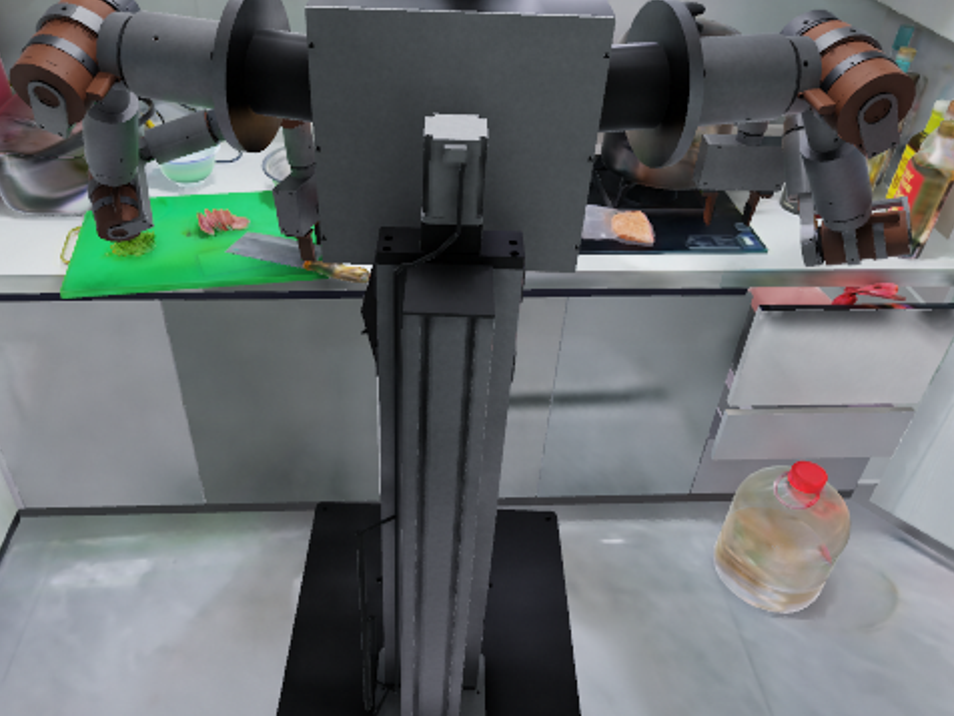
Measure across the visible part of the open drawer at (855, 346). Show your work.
True span ≈ 42.1 cm
Endpoints: (735, 350), (949, 343)
Span in pixels = √((949 - 735)² + (350 - 343)²) = 214 px
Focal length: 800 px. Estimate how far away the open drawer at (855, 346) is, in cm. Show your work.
Distance = focal length · true span / span in pixels = 800 · 42.1 / 214 = 157.4 cm
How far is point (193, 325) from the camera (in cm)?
158.7
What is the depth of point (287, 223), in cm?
134.0
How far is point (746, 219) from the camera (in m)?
1.419
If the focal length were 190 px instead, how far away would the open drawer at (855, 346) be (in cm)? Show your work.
Distance = focal length · true span / span in pixels = 190 · 42.1 / 214 = 37.4 cm
